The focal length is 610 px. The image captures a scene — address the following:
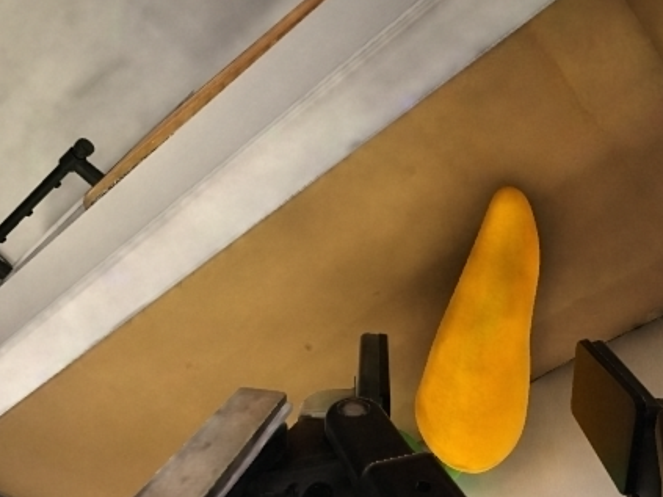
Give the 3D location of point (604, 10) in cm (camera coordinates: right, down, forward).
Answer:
(6.9, -6.0, 14.5)

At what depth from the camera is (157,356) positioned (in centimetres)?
23.2

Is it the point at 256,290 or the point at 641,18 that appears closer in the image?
the point at 641,18

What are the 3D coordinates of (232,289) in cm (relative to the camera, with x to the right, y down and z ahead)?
(-3.3, 1.3, 21.0)

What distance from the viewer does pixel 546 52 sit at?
0.506ft

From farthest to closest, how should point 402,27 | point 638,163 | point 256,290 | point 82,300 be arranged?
point 256,290
point 638,163
point 82,300
point 402,27

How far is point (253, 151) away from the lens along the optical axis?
10.3 centimetres

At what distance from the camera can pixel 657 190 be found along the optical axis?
181 mm

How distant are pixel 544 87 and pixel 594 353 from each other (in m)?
0.072

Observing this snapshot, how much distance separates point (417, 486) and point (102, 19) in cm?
68.3

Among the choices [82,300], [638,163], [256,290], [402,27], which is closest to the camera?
[402,27]

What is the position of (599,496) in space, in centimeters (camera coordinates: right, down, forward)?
(8.6, 7.9, 19.4)

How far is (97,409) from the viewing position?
0.253 meters

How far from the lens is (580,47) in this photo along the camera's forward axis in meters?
0.152

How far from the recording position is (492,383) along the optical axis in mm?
192

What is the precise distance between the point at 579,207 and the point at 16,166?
75.3cm

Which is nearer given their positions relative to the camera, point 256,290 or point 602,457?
point 602,457

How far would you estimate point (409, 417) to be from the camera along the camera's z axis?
0.843ft

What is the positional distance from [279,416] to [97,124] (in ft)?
2.266

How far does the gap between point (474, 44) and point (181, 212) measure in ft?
0.193

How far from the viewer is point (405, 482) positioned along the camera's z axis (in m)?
0.092

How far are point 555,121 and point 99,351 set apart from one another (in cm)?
17.7
